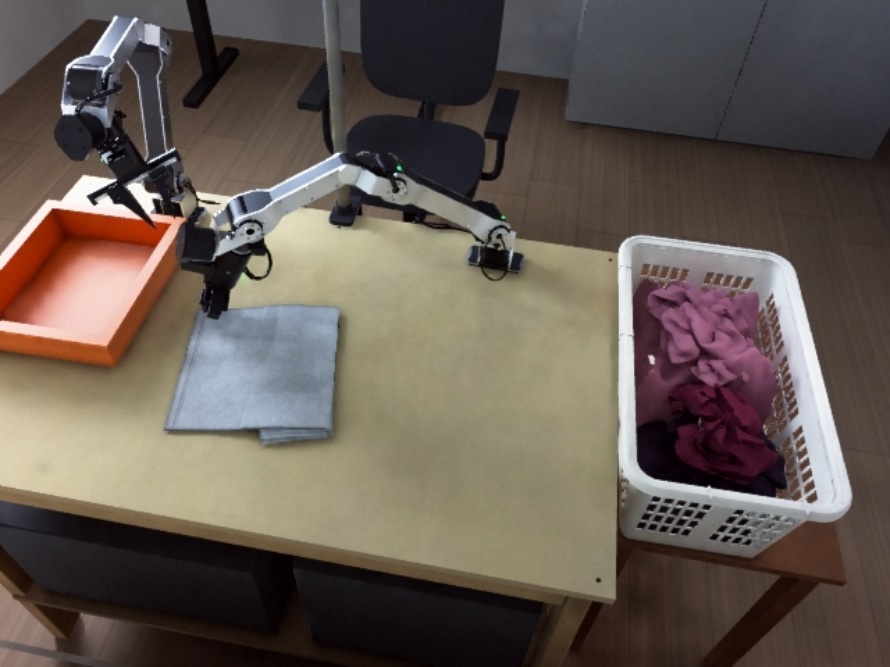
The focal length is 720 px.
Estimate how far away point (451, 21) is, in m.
2.276
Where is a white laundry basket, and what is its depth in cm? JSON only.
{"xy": [818, 416], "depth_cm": 122.3}
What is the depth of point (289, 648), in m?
1.526
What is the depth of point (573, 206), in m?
3.018
